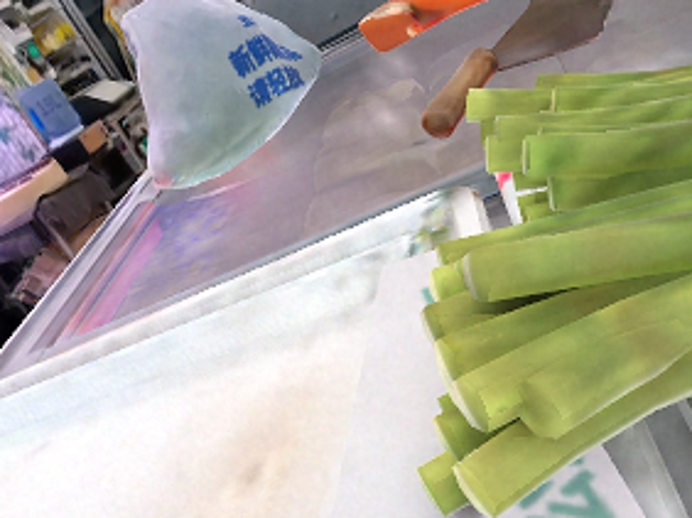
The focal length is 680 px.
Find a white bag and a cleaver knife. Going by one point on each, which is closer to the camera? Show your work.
White bag: pixel (226, 84), depth ≈ 79.7 cm
Cleaver knife: pixel (572, 23), depth ≈ 60.3 cm
Comparison: 60.3 < 79.7
Answer: cleaver knife
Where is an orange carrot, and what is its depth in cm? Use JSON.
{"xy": [398, 15], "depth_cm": 86.3}
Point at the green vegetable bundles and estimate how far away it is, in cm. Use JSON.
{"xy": [541, 364], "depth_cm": 17.0}
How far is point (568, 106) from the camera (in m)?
0.266
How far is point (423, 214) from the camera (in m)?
0.383
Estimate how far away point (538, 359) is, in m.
0.171
